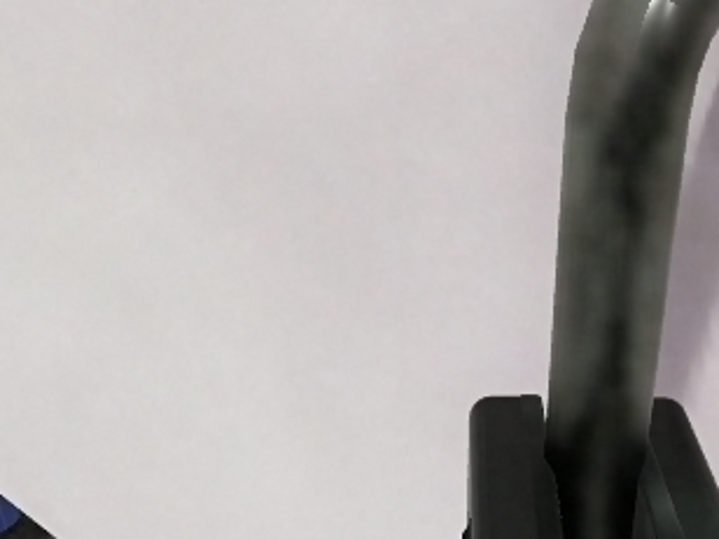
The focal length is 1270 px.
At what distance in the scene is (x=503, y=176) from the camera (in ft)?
0.445

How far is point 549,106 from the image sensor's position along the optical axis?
0.126 meters

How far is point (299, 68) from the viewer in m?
0.151

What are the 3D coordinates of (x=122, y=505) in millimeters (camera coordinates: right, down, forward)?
(-46, 46, 256)

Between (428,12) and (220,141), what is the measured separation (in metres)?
0.047

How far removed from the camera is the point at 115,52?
17.7 cm

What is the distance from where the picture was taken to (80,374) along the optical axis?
0.783 ft

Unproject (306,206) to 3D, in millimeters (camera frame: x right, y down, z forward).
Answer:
(-7, -8, 163)

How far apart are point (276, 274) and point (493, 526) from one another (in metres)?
0.089

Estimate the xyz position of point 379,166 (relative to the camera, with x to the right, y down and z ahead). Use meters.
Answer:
(0.002, -0.012, 0.149)

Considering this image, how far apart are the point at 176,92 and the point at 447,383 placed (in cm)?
5.3

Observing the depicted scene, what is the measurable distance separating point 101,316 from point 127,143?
0.145ft

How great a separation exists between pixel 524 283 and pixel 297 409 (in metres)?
0.059

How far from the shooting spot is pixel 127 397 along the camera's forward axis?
0.753 feet

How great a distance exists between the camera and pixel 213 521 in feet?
0.755

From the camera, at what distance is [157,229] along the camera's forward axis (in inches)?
7.59

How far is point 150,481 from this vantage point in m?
0.241

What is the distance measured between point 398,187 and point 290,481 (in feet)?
0.232
